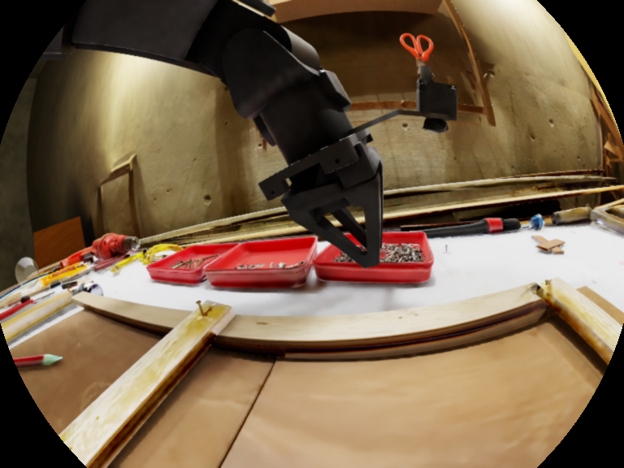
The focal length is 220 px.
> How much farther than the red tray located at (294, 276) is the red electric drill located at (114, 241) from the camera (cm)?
20.1 cm
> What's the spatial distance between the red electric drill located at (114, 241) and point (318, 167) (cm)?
55.3 cm
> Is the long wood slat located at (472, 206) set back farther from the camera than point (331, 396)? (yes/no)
yes
